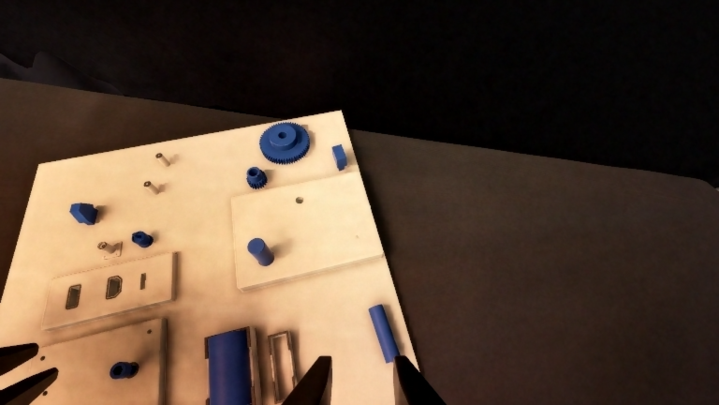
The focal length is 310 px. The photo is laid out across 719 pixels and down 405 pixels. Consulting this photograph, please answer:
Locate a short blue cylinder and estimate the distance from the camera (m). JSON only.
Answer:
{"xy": [266, 257], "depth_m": 0.297}

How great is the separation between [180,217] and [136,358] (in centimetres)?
14.4

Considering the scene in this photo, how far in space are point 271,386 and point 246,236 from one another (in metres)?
0.14

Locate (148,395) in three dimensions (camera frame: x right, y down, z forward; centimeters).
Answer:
(-18.0, 16.4, 26.3)

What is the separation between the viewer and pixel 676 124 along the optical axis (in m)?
0.86

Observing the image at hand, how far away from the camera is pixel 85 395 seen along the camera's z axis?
263 mm

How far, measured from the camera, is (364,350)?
289 mm

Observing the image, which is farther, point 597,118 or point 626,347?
point 597,118

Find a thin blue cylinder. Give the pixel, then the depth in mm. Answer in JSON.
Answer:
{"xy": [374, 312], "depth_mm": 292}

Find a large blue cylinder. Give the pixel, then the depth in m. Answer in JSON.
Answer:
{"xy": [234, 351], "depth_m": 0.260}

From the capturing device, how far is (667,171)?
1.01 m

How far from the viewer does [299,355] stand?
28.6 cm

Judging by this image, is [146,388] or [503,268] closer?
[146,388]

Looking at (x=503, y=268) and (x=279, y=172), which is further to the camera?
(x=279, y=172)

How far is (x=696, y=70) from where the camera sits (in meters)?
0.70

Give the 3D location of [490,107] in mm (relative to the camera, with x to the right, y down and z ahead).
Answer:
(384, -279, 906)

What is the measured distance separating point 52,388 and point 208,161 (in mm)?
254

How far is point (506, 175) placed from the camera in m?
0.39

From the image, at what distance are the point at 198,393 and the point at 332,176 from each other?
24.4cm

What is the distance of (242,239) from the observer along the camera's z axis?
32.4 cm
